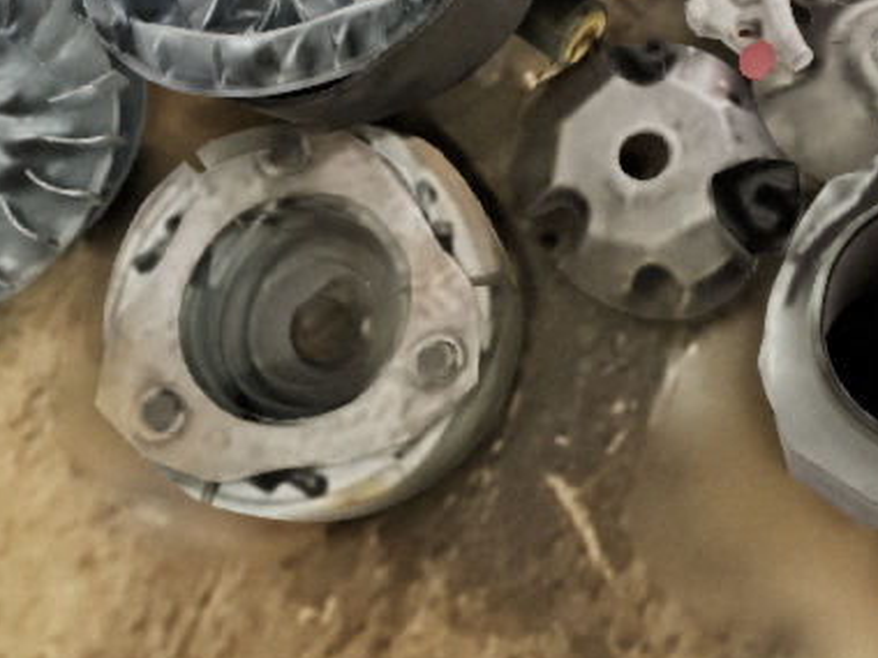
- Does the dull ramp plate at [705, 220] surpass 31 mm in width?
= Yes
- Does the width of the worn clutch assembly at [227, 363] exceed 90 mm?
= Yes
